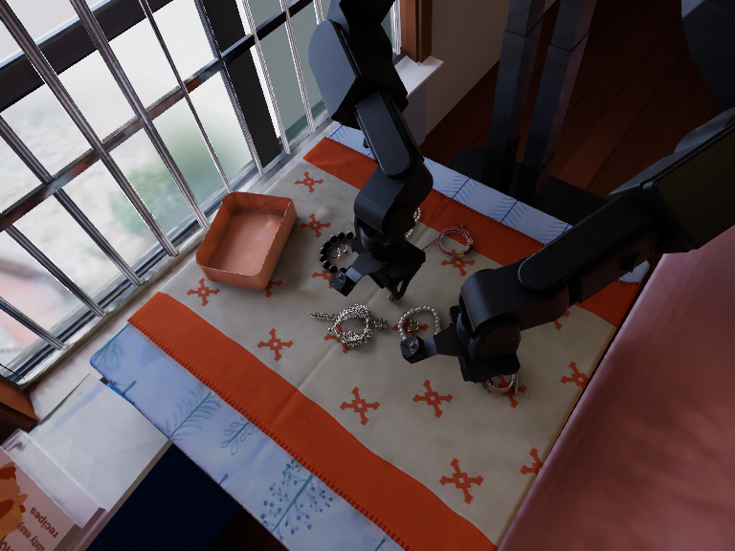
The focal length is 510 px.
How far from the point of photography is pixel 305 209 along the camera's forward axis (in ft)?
3.299

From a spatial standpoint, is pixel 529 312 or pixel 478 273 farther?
pixel 478 273

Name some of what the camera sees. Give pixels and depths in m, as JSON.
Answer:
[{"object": "black bead bracelet", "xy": [340, 236], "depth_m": 0.944}, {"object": "orange-pink tray", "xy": [232, 256], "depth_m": 0.956}]

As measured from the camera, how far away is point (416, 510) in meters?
0.696

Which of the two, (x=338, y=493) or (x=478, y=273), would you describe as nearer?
(x=478, y=273)

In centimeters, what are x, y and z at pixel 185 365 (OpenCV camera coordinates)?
(-29.9, 14.8, 84.4)

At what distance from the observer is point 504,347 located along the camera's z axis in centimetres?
59.8

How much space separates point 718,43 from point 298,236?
681 millimetres

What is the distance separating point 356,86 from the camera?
2.375ft

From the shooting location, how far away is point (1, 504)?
848 millimetres

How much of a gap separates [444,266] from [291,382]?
0.329m

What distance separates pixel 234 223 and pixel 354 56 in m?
0.414

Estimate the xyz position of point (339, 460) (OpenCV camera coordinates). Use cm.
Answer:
(-4.1, 26.7, 74.1)

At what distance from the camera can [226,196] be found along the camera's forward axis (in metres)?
0.979

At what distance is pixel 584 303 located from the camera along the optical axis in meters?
0.842

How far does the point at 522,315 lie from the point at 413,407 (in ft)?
0.932

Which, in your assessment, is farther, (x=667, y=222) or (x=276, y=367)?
(x=276, y=367)

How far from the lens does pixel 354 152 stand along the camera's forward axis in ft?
3.544
